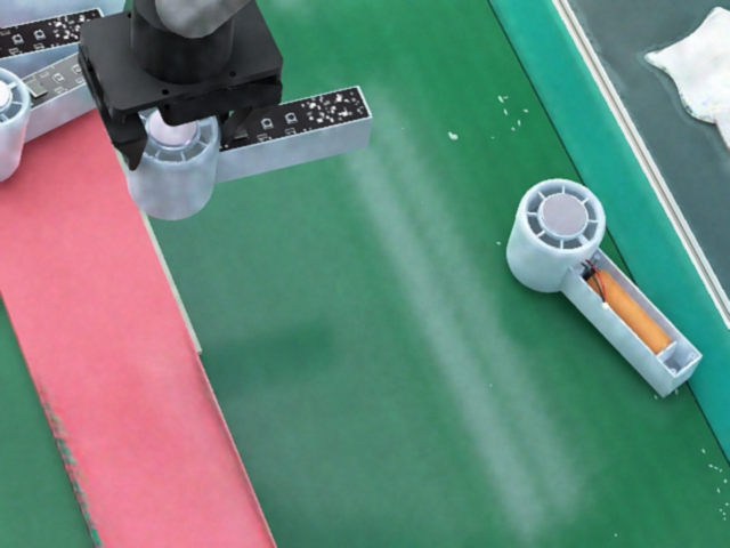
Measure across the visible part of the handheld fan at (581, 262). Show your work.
True size ≈ 15.5 cm
Opposite edges: (521, 202), (692, 373)
Size in pixels = √((692 − 521)² + (373 − 202)²) = 242 px
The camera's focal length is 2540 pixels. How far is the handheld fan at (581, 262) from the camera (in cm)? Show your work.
Depth = focal length × true size ÷ size in pixels = 2540 × 15.5 ÷ 242 = 162.7 cm
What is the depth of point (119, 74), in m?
1.42
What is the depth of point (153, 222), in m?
1.68
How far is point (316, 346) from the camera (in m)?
1.64
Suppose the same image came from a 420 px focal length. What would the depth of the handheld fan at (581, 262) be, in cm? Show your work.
Depth = focal length × true size ÷ size in pixels = 420 × 15.5 ÷ 242 = 26.9 cm
